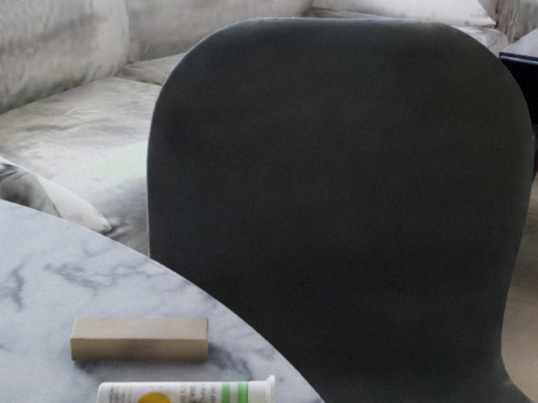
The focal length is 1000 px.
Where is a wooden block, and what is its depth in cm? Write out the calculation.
Position in the image: (193, 342)
Opposite edges: (70, 339), (208, 339)
Apparent size = 208 − 70 = 138 px
Real size ≈ 7.6 cm
Distance from the camera = focal length × real size / apparent size = 1000 × 7.6 / 138 = 55.1 cm
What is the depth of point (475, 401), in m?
1.053
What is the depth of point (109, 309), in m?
0.610
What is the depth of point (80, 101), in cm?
214.5
